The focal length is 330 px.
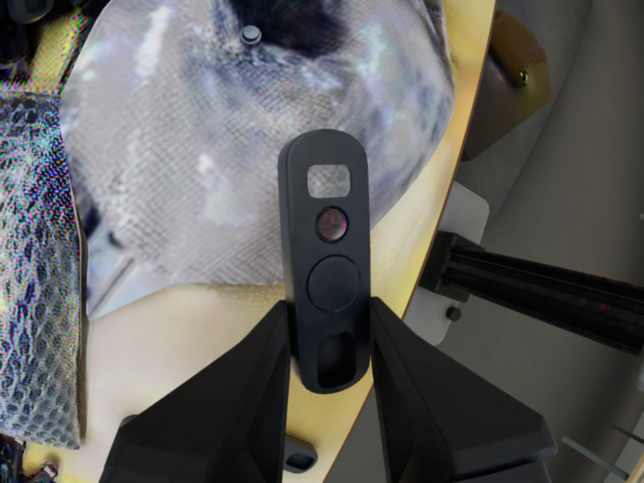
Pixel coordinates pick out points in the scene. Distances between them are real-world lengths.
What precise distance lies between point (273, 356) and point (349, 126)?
0.377 ft

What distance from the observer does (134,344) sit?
0.592ft

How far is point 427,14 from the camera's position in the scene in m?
0.192

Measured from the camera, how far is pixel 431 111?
163 mm

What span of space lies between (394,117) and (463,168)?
1079mm

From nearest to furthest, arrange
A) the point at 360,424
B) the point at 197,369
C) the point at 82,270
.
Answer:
the point at 82,270 → the point at 197,369 → the point at 360,424

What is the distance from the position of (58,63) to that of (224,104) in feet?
0.404

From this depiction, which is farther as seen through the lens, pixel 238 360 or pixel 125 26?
pixel 125 26

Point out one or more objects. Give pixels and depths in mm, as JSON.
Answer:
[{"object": "grey housing", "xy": [319, 290], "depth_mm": 104}]

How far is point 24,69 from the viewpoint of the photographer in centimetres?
13.1

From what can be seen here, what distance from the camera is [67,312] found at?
0.473ft

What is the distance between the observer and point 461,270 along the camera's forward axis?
2.392 feet

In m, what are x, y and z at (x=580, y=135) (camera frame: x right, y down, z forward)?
(1.378, -0.566, 1.344)

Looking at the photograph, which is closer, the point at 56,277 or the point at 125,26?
the point at 125,26

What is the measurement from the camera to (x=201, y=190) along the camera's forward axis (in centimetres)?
15.5

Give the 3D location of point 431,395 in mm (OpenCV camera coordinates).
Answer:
(20, 28, 53)

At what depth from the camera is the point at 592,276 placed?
0.420 m

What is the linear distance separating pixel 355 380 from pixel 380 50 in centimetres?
15.6
